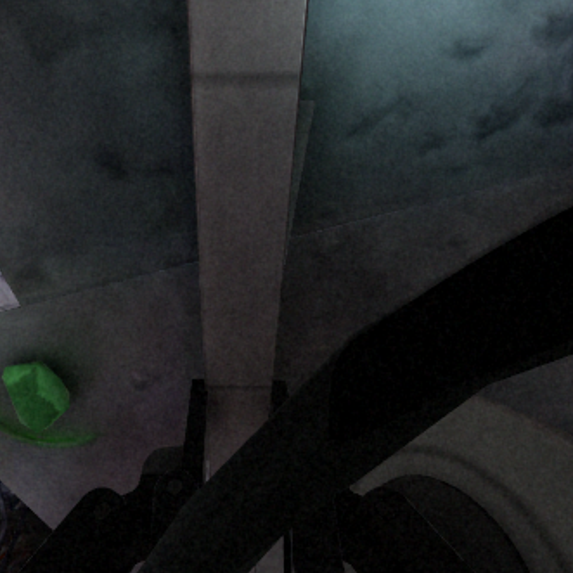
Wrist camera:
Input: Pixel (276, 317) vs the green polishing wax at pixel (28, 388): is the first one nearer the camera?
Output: Yes
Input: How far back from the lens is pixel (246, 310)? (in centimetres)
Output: Approximately 10.8cm.
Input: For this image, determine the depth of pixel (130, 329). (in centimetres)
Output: That's 13.9cm.
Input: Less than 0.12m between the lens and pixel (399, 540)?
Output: Yes
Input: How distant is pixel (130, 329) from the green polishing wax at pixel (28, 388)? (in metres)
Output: Approximately 0.054m.
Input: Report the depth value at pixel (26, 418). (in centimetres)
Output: I'd say 13.7cm.
